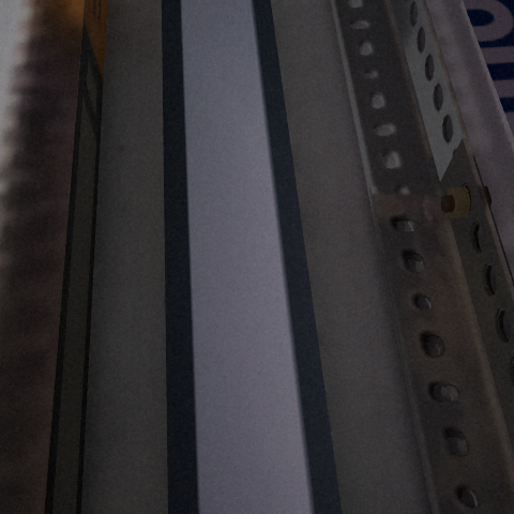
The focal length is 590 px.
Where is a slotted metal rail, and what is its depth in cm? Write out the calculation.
Pixel: (450, 247)
Edges: (383, 269), (503, 245)
Size in pixels = √((503 − 383)² + (269 − 245)²) = 122 px
True size ≈ 5.0 cm
Depth = focal length × true size ÷ size in pixels = 590 × 5.0 ÷ 122 = 24.2 cm
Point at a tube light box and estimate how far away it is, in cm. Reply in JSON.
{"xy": [262, 371], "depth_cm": 19.7}
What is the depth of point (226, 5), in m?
0.280
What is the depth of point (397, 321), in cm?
24.6
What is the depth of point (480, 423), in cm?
22.5
